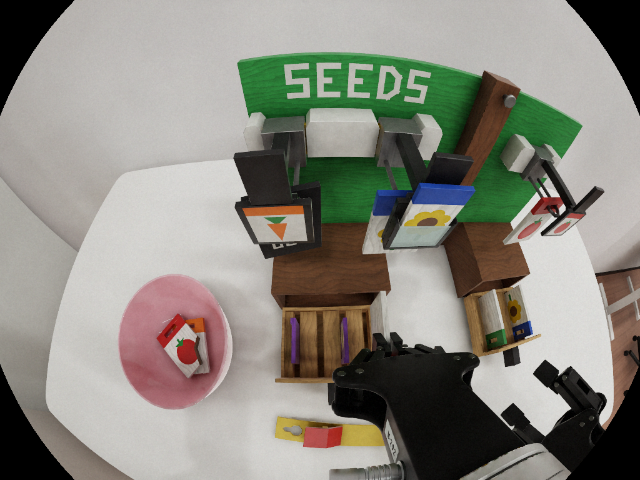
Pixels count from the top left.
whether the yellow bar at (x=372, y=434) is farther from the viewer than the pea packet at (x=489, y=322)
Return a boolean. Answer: False
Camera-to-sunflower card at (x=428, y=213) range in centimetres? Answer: 10.9cm
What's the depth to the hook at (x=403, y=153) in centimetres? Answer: 13.3cm
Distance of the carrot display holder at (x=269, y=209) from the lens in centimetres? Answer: 11.2cm
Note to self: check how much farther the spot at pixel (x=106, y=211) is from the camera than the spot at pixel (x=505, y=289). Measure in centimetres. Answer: 12.8cm
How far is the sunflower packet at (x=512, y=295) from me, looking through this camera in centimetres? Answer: 24.2cm
